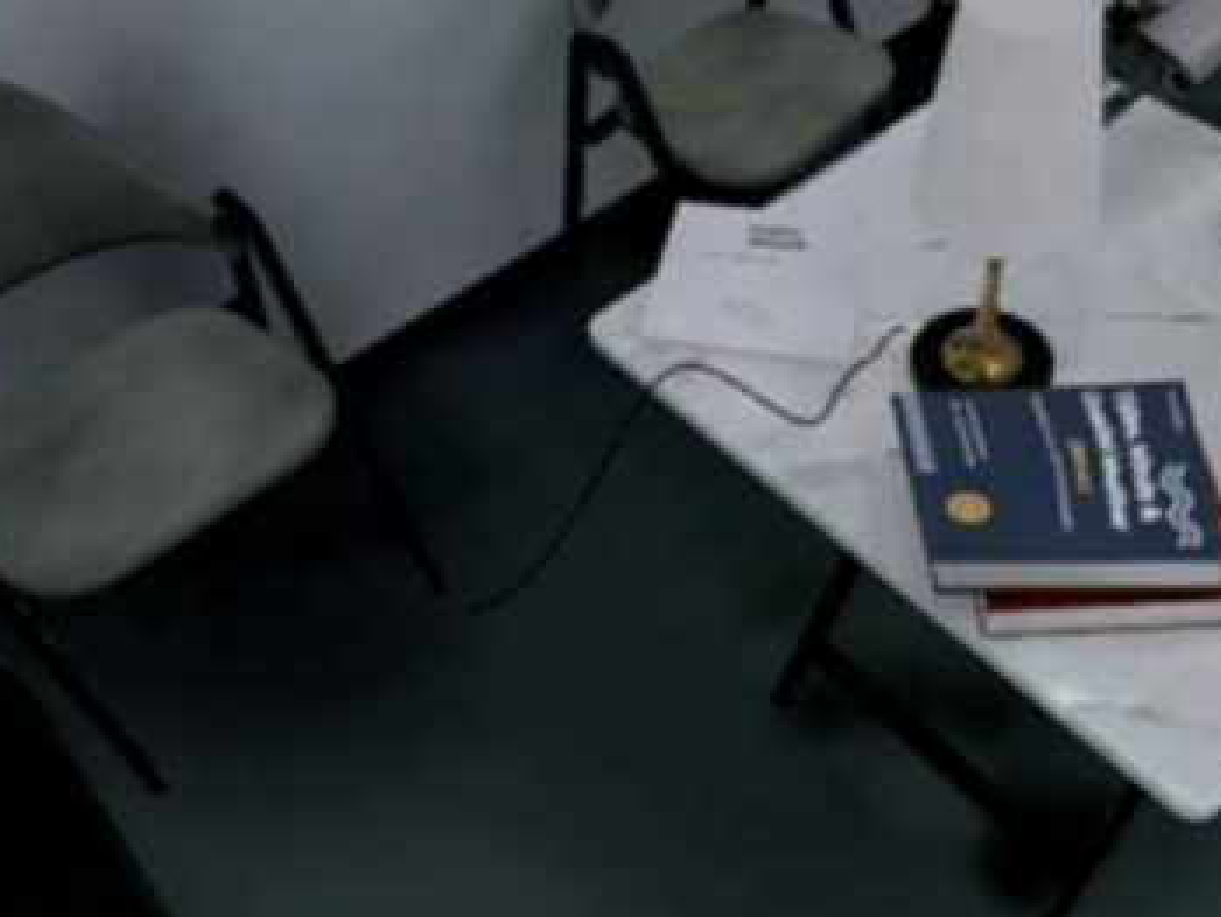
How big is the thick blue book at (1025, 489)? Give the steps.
Actual size ≈ 23.1 cm
Edges: (913, 494), (1210, 481)
Apparent size = √((1210 - 913)² + (494 - 481)²) = 297 px
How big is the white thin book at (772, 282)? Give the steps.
Actual size ≈ 20.9 cm
Edges: (658, 266), (860, 295)
Apparent size = √((860 - 658)² + (295 - 266)²) = 204 px
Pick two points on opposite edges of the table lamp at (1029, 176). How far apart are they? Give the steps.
Actual size ≈ 14.4 cm
Edges: (914, 176), (1102, 176)
Apparent size = 1102 - 914 = 188 px
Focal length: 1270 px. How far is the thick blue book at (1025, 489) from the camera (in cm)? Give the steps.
Depth = focal length × actual size / apparent size = 1270 × 23.1 / 297 = 98.8 cm
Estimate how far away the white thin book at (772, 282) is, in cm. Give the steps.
Depth = focal length × actual size / apparent size = 1270 × 20.9 / 204 = 130.1 cm
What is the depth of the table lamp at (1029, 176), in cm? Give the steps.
Depth = focal length × actual size / apparent size = 1270 × 14.4 / 188 = 97.3 cm
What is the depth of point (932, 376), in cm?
116.5
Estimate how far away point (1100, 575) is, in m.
0.96
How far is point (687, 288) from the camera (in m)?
1.28
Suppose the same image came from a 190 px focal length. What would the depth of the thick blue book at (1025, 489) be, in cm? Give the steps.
Depth = focal length × actual size / apparent size = 190 × 23.1 / 297 = 14.8 cm
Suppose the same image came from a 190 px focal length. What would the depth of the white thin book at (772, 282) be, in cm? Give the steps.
Depth = focal length × actual size / apparent size = 190 × 20.9 / 204 = 19.5 cm
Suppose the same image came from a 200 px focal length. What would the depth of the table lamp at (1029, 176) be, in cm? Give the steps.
Depth = focal length × actual size / apparent size = 200 × 14.4 / 188 = 15.3 cm
